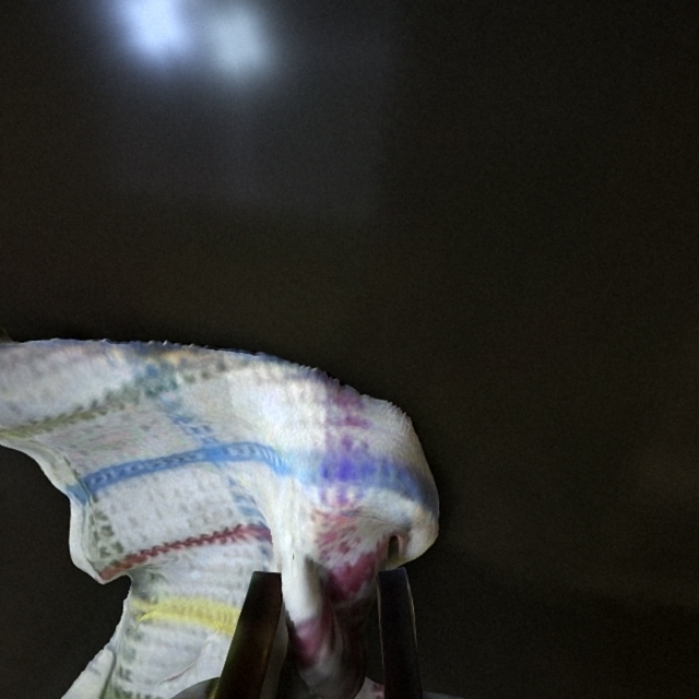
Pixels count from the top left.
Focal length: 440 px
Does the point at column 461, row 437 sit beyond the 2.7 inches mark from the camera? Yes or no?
Yes
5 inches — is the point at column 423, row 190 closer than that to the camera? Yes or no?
Yes
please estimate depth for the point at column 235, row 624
5.1 inches
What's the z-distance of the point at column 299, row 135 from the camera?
3.7 inches
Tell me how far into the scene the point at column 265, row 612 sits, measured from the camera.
3.7 inches
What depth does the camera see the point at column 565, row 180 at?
3.4 inches
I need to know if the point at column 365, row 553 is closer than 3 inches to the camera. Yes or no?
No
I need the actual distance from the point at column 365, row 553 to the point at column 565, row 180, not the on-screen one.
3.7 inches
